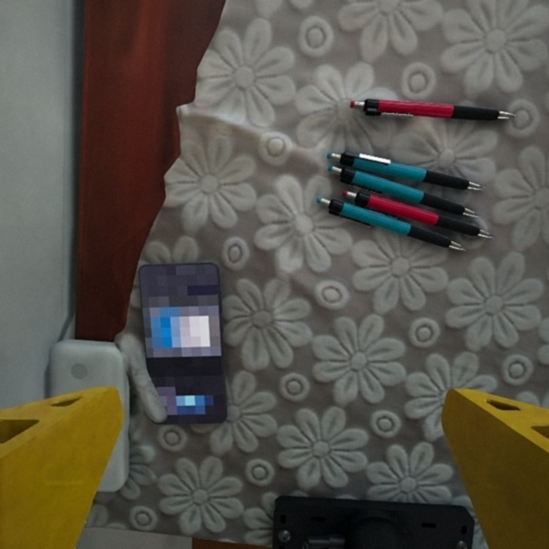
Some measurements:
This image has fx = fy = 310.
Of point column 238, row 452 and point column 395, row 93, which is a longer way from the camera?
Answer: Point column 238, row 452.
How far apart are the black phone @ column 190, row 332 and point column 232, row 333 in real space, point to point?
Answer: 39 millimeters.
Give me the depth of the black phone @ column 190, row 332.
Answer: 301 millimeters.
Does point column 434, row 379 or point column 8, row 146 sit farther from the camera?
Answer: Point column 434, row 379.
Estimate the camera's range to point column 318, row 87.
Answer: 276 millimeters.
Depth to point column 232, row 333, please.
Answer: 306 millimeters.
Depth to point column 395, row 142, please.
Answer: 280 millimeters.
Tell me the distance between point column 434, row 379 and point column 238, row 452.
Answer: 210 millimeters.
